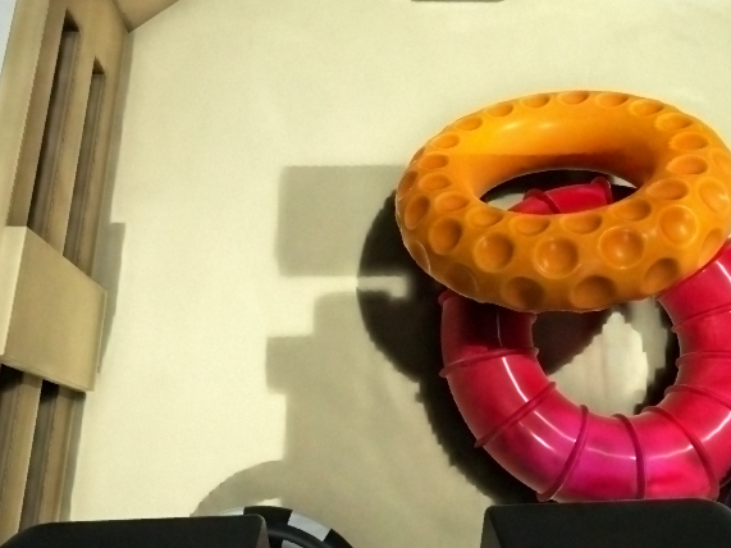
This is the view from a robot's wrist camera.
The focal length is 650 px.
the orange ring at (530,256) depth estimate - 14.6 centimetres.
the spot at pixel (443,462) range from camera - 18.5 centimetres.
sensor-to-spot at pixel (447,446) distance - 18.7 centimetres.
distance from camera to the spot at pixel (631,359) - 19.6 centimetres.
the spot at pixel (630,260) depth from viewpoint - 14.2 centimetres.
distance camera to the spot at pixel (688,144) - 16.5 centimetres.
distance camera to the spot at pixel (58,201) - 18.0 centimetres.
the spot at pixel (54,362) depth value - 16.6 centimetres.
